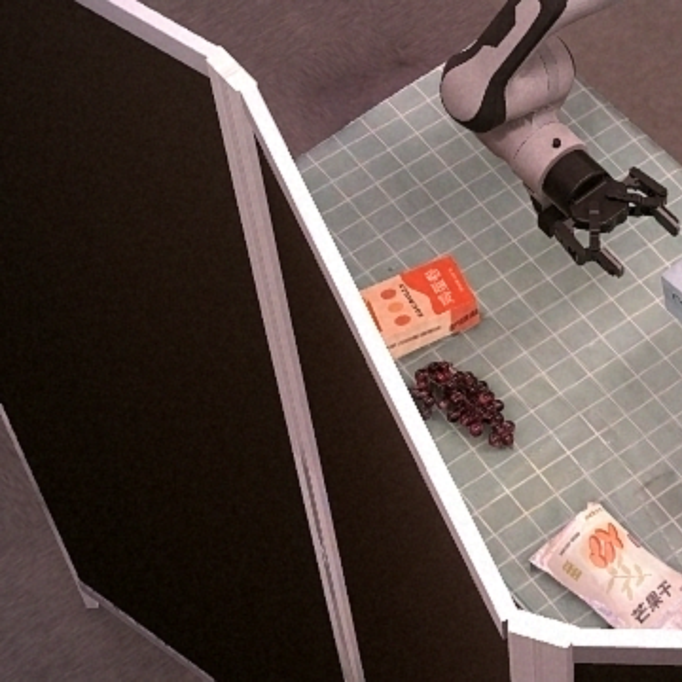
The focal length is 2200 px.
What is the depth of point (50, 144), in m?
2.159
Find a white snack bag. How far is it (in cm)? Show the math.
Location: (599, 544)
Edge pixels: (599, 613), (648, 551)
Size in the image = √((648 − 599)² + (613 − 551)²) = 79 px
Physical size ≈ 9.8 cm
Distance = focal length × physical size ÷ size in the image = 2200 × 9.8 ÷ 79 = 272.9 cm
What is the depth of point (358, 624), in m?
2.575
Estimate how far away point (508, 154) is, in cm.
276.2
